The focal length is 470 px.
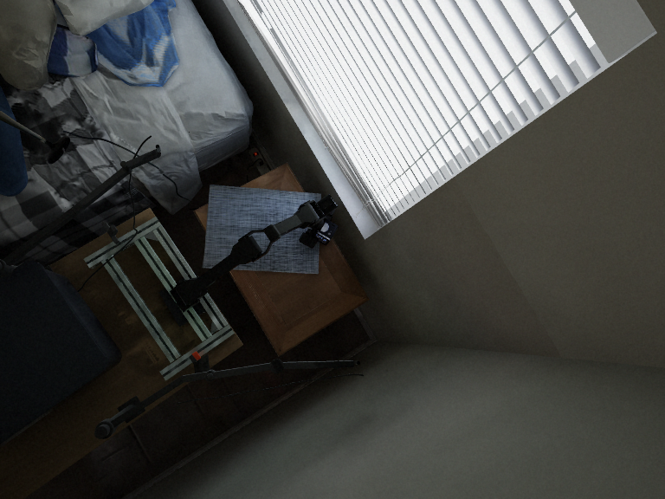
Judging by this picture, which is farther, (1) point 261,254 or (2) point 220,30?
(2) point 220,30

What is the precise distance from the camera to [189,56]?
1.905 metres

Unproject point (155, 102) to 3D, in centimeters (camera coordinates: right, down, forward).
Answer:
(-68.8, -57.0, 184.4)

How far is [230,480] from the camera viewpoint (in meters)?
1.562

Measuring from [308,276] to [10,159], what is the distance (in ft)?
3.740

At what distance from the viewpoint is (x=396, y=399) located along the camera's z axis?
1.406 metres

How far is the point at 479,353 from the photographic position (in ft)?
4.560

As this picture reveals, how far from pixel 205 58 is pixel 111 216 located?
2.443 feet

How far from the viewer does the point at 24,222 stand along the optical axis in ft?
5.538

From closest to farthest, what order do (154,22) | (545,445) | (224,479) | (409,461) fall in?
(545,445)
(409,461)
(224,479)
(154,22)

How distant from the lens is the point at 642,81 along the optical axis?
589 millimetres

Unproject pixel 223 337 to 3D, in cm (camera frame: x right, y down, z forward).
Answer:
(-37.9, 30.6, 165.3)

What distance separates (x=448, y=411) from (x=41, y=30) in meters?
1.779

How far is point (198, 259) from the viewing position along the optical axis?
7.985 feet

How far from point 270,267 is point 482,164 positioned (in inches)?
42.59

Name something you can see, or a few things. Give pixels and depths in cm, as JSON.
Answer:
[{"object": "window blinds", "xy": [299, 87], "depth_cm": 175.5}]

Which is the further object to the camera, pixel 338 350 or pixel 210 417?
pixel 338 350

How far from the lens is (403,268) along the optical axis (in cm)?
162.0
